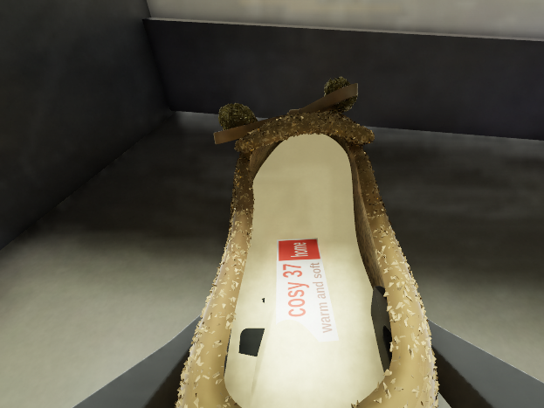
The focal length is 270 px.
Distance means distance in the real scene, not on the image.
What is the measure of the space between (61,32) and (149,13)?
0.11m

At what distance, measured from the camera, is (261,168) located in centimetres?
22.4

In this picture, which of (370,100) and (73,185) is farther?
(370,100)

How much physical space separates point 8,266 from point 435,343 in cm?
22.8

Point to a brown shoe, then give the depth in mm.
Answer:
(326, 257), 147 mm

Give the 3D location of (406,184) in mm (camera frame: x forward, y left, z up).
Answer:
(218, -120, 17)

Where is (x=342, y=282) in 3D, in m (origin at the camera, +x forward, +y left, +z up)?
(0.134, -0.039, -0.040)

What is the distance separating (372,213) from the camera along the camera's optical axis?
0.10 m

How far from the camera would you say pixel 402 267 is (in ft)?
0.23

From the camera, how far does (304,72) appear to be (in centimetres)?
27.9

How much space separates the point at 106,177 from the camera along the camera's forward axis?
25.3 cm

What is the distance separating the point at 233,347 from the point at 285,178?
0.12 metres

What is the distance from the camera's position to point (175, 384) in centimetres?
6.5

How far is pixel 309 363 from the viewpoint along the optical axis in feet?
0.34

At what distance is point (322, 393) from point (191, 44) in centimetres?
31.9

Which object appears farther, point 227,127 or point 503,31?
point 503,31

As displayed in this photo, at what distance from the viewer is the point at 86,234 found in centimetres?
20.1

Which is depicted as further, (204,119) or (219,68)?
(204,119)
